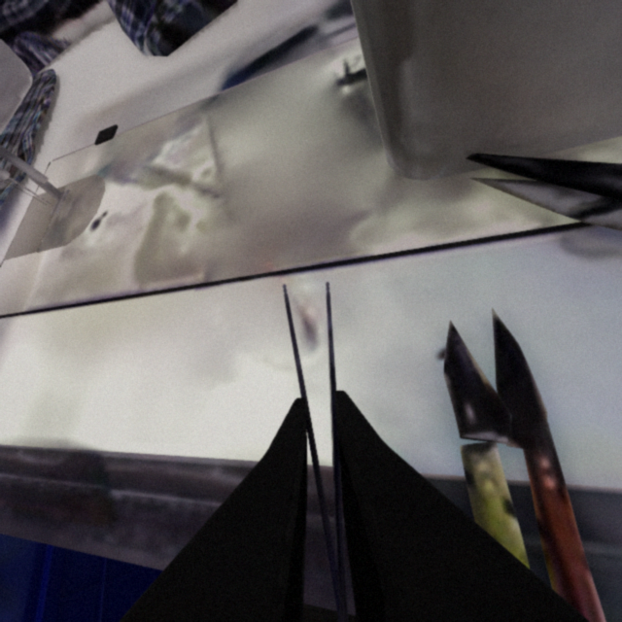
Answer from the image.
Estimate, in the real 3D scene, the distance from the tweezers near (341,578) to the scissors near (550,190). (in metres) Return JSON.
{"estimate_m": 0.149}
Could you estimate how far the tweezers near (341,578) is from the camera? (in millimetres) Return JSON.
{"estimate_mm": 77}
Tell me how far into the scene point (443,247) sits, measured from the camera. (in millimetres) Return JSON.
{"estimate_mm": 143}
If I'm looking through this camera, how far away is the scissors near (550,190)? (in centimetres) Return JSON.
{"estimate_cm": 12.8}
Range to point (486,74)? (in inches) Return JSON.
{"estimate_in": 4.4}
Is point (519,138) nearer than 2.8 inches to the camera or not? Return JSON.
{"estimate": false}
